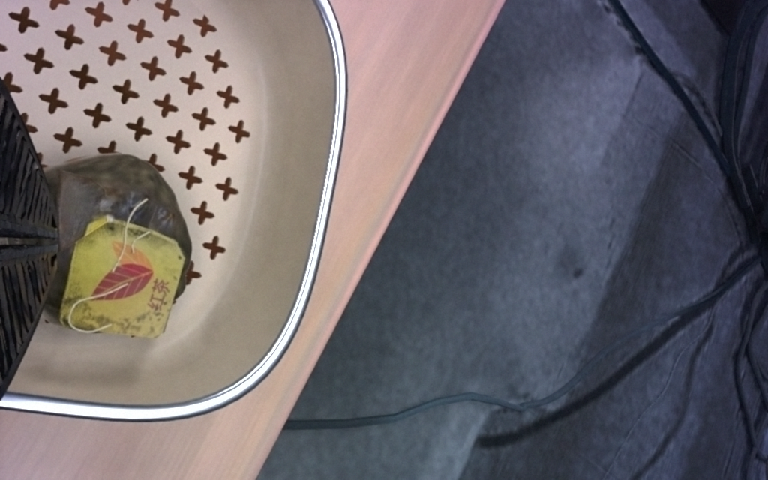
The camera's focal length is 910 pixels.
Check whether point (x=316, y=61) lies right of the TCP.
Yep.

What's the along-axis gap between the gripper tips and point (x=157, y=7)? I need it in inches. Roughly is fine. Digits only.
4

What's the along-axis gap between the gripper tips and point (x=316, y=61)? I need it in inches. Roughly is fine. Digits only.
3

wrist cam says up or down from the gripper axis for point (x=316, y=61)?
up

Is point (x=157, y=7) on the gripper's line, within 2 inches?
Nope.

